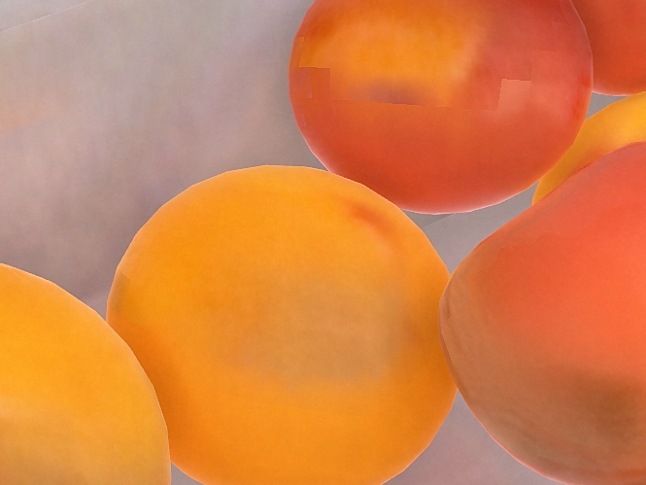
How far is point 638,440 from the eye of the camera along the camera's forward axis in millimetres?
262

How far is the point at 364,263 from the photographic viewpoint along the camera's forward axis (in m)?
0.29

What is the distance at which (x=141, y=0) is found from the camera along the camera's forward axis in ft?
1.03

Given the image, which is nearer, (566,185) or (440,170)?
(566,185)

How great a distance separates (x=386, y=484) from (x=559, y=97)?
0.280 ft

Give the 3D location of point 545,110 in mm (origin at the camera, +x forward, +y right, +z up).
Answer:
(305, 42, 25)

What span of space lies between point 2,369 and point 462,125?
98 mm

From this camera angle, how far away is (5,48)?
303mm

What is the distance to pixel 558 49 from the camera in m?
0.30

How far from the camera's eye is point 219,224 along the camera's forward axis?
29.1cm

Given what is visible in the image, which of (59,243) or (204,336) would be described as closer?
(204,336)

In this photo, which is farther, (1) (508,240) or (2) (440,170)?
(2) (440,170)

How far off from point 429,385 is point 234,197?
0.05 m

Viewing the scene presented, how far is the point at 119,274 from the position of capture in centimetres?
30.5

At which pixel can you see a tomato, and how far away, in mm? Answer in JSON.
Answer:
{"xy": [584, 331], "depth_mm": 258}

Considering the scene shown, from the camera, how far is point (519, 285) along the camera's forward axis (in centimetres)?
26.4

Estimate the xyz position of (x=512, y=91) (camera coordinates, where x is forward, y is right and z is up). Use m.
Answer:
(0.301, 0.035, 0.028)

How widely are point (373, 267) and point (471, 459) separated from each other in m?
0.06
